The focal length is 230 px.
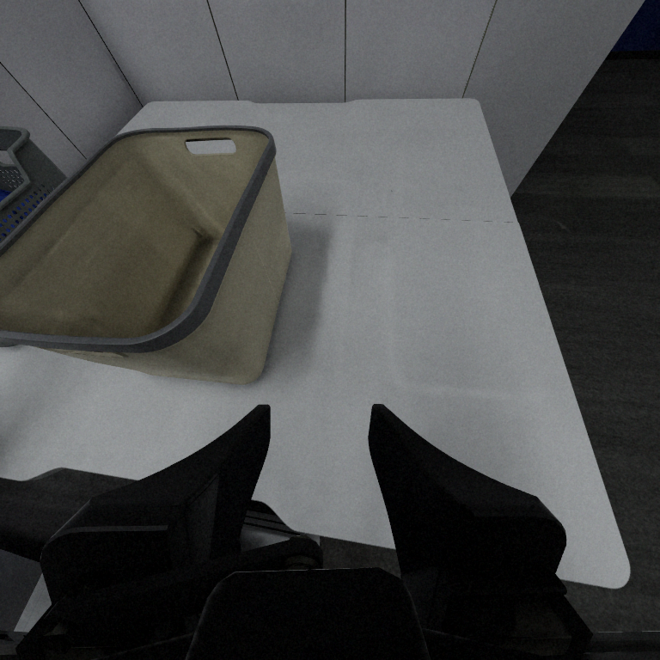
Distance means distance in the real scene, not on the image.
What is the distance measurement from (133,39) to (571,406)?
1.545 m

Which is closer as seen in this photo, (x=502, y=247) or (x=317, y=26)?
(x=502, y=247)

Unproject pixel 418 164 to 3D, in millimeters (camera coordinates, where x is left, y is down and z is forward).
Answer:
(-241, -449, 625)

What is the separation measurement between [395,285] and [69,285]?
0.495 m

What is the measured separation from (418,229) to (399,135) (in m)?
0.398

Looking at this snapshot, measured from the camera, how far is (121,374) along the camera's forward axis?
1.324 ft

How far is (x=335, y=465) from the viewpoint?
0.327m

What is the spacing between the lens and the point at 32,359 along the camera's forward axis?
1.395 ft

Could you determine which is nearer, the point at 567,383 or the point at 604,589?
the point at 567,383

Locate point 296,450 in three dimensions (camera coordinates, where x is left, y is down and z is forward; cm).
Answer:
(4.8, 17.7, 33.7)

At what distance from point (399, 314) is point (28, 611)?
2.694 feet

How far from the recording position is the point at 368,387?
37.2cm

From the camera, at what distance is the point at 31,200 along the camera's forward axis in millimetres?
406

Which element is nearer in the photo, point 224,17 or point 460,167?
point 460,167

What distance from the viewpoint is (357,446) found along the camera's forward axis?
1.102 ft

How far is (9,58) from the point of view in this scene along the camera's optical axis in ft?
1.833

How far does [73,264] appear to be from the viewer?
30.3 cm
